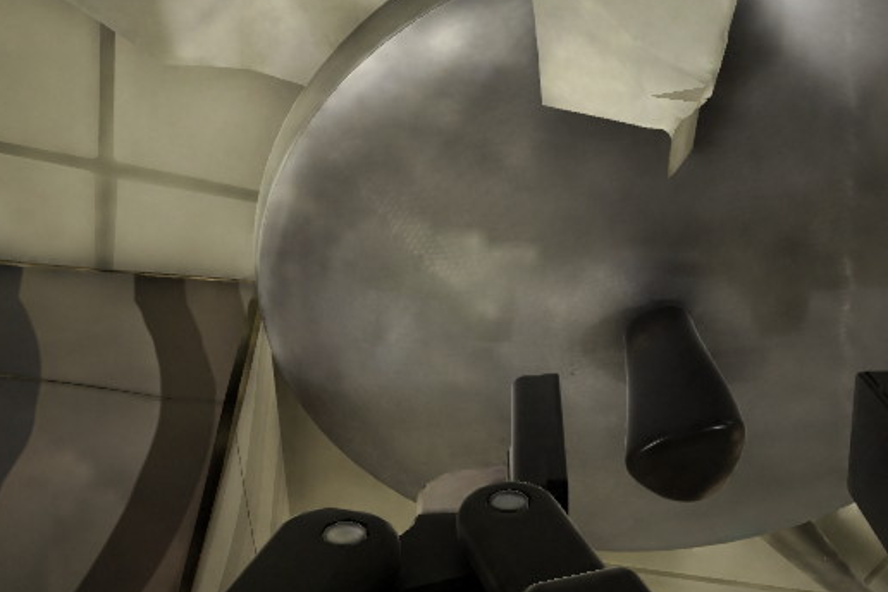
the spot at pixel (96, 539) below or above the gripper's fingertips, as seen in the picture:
Below
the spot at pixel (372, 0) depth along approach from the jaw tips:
0.025 metres
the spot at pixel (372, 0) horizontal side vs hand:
Left
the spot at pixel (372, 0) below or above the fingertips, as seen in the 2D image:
Above
